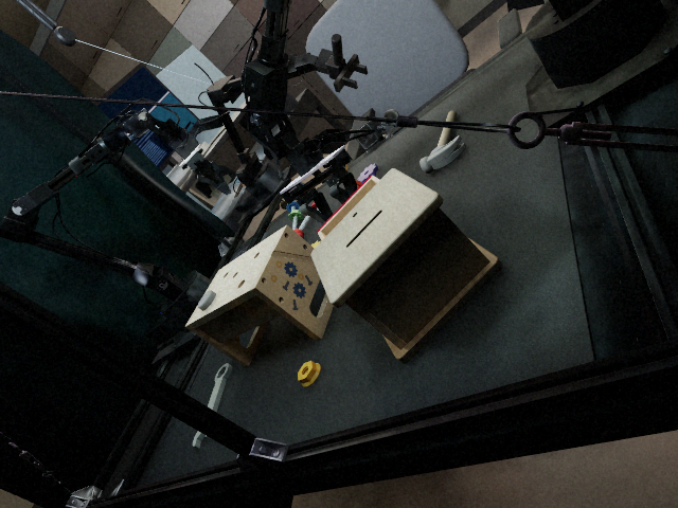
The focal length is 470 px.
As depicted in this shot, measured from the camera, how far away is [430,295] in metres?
0.494

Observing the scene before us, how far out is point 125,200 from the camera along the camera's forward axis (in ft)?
4.167

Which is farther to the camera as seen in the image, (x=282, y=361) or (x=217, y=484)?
(x=282, y=361)

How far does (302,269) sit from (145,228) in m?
0.756

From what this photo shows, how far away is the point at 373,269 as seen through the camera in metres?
0.462

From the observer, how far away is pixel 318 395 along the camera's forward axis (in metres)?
0.593

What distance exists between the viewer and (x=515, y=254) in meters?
0.492

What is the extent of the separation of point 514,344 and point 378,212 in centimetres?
20.1

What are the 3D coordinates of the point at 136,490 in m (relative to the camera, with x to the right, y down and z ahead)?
(-0.331, 0.386, 0.770)

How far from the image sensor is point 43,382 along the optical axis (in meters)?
0.964

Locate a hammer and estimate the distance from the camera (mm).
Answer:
(445,149), 724 mm

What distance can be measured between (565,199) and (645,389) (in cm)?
23.2

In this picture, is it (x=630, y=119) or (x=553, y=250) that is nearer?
(x=553, y=250)

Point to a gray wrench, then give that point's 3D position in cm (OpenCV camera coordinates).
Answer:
(227,372), at (-19.9, 21.0, 84.0)

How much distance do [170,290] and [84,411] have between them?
1.011ft

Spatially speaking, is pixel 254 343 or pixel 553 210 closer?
pixel 553 210

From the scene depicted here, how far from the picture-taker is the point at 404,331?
0.502 meters

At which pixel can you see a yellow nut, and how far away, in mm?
(305, 373), 636 mm

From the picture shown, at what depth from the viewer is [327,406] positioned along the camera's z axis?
562 millimetres

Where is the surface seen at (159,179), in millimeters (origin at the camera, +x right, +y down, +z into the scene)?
(-578, -240, 1518)
